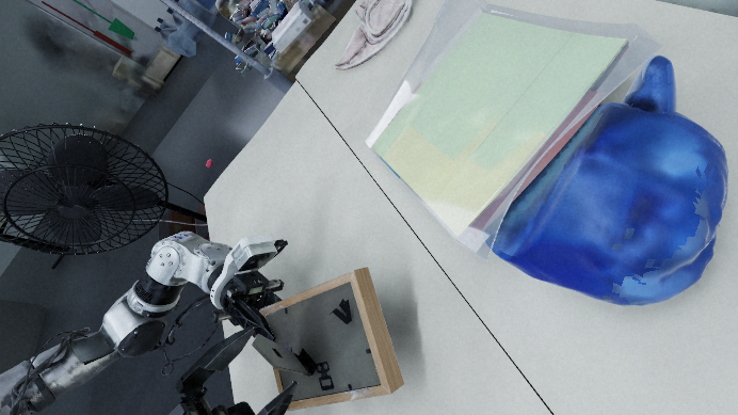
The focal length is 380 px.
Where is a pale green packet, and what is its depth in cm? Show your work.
Position in the image: (500, 100)
Endpoints: (412, 194), (555, 17)
Size in the image = √((555 − 412)² + (194 − 17)²) = 228 px
Real size ≈ 28.0 cm
Distance from the camera = focal length × real size ÷ size in the image = 380 × 28.0 ÷ 228 = 46.7 cm
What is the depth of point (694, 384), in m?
0.286
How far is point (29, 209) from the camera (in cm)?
97.8
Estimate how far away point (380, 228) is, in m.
0.555
